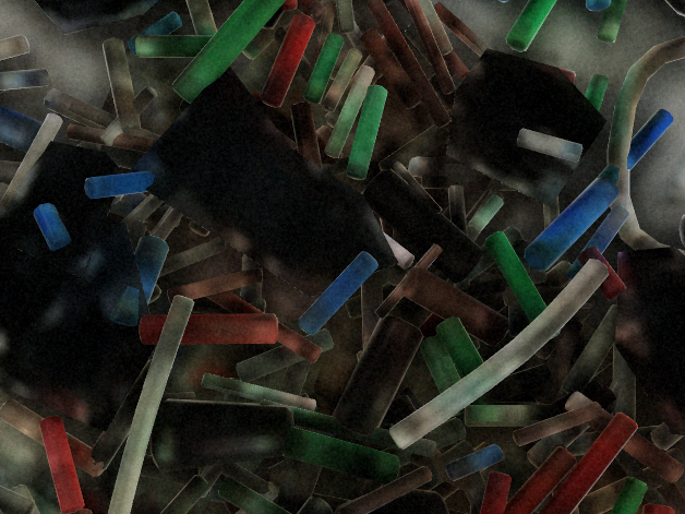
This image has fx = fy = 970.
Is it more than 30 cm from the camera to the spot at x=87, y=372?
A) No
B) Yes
A) No
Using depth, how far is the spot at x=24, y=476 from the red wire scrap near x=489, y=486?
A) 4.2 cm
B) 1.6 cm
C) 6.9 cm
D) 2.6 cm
C) 6.9 cm
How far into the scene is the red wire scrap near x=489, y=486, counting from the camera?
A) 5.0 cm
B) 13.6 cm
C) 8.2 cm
B) 13.6 cm
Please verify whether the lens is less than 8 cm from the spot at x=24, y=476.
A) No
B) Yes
A) No
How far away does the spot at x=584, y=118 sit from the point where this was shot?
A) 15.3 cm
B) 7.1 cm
A) 15.3 cm
